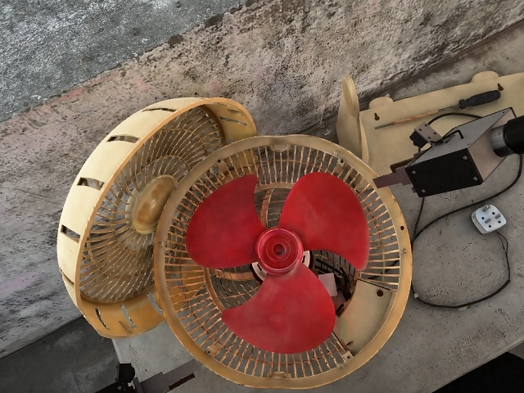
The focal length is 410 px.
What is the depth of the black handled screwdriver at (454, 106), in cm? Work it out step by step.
True span ~ 24.6 cm
Edges: (375, 129), (500, 93)
Span in the image = sqrt((500 - 375)**2 + (129 - 93)**2) = 130 px
Depth = focal length * true span / span in the image = 410 * 24.6 / 130 = 77.6 cm
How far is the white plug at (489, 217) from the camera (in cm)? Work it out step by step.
True span ~ 4.7 cm
Edges: (476, 226), (499, 211)
Span in the image = sqrt((499 - 476)**2 + (226 - 211)**2) = 27 px
Depth = focal length * true span / span in the image = 410 * 4.7 / 27 = 71.4 cm
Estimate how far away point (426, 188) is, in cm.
50.8
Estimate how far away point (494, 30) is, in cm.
86.6
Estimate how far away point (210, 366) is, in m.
0.601
